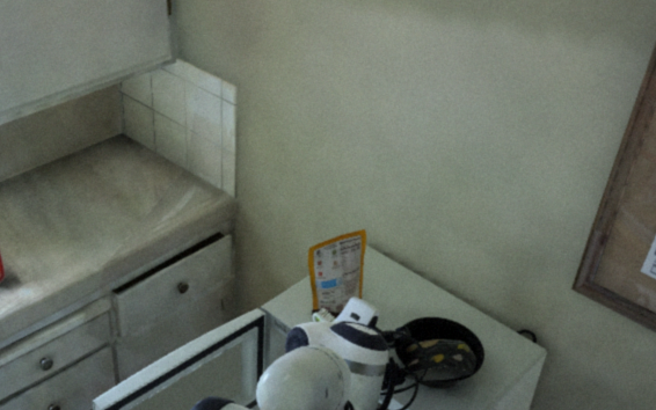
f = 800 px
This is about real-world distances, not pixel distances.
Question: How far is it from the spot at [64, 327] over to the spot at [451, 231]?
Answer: 3 feet

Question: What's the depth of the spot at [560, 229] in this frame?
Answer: 5 feet

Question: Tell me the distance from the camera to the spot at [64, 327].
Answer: 7 feet

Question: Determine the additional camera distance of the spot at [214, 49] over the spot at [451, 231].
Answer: 1 foot

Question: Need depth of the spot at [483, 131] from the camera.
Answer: 5 feet

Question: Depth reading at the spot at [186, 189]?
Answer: 8 feet

